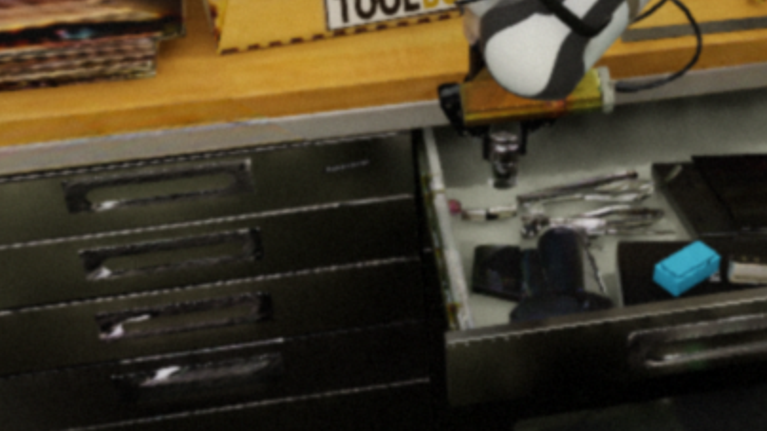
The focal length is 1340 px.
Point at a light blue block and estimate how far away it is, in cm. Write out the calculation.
Pixel: (690, 274)
Edge pixels: (659, 284), (715, 250)
Apparent size = √((715 − 659)² + (284 − 250)²) = 66 px
Actual size ≈ 6.9 cm
Depth = focal length × actual size / apparent size = 1340 × 6.9 / 66 = 140.1 cm
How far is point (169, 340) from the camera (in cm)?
162.4
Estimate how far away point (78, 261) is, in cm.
153.7
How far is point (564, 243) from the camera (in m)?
1.395
